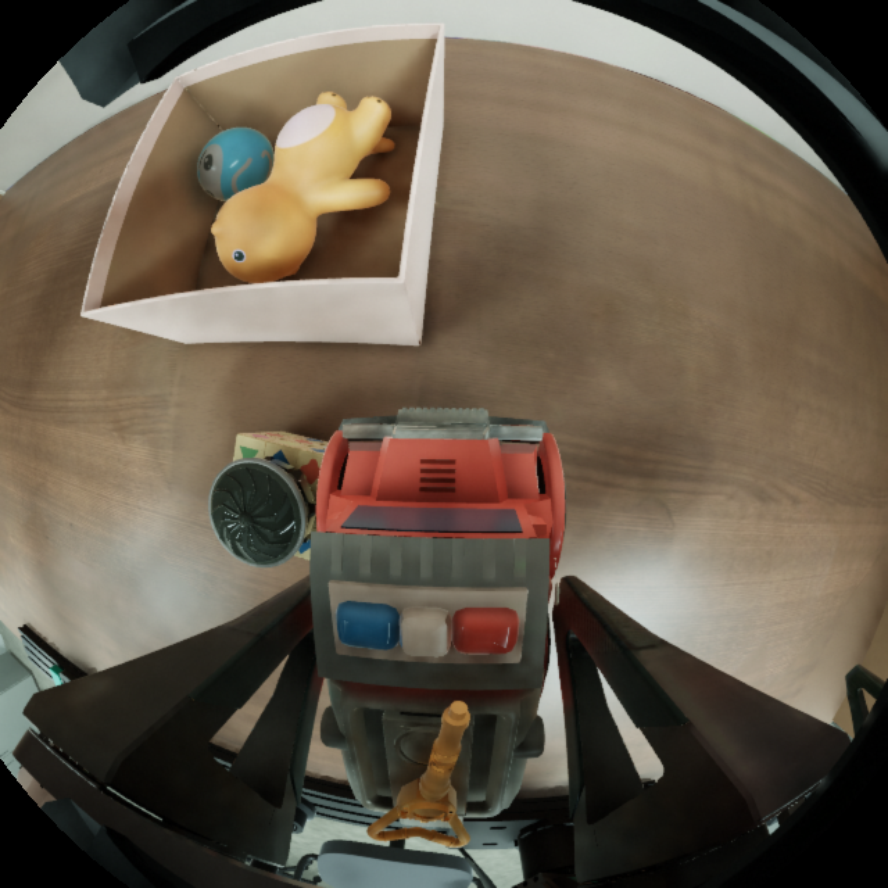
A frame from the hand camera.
Query: Where do I need to move, side to side and up and down, to be pointing at the small dark round disc near (x=251, y=491)?
Result: 0.08 m left; 0.00 m up
Query: Where do I need to move, side to side and up and down, to be pointing at the yellow animal toy near (x=315, y=144)?
Result: 0.08 m left; 0.17 m up
Query: Is the yellow animal toy near (x=315, y=144) beyond where the jaws end up after a 0.2 m advance along their pointing direction?
Result: No
Query: If the hand keeps moving straight where it points, how far until the fingertips are level with the small dark round disc near (x=251, y=491)?
Result: 0.05 m
